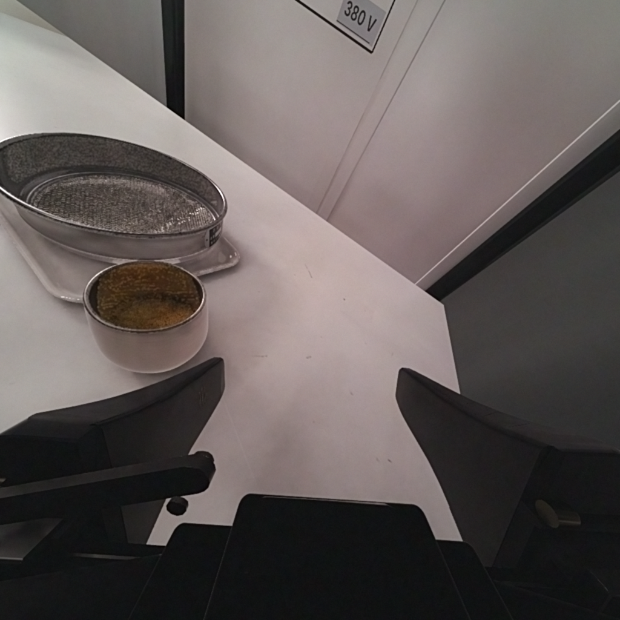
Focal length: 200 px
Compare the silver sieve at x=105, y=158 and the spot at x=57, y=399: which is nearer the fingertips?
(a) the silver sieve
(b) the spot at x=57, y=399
(b) the spot at x=57, y=399

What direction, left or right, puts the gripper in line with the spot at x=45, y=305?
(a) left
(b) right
(a) left

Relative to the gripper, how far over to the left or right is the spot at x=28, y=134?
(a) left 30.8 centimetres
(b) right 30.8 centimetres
(a) left 30.8 centimetres

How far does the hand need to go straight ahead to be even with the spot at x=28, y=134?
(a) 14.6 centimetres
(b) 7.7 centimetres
(a) 14.6 centimetres

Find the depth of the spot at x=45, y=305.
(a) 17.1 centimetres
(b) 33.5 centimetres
(a) 17.1 centimetres

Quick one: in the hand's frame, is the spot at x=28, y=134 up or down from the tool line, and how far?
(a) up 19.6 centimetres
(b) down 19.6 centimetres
(a) up 19.6 centimetres

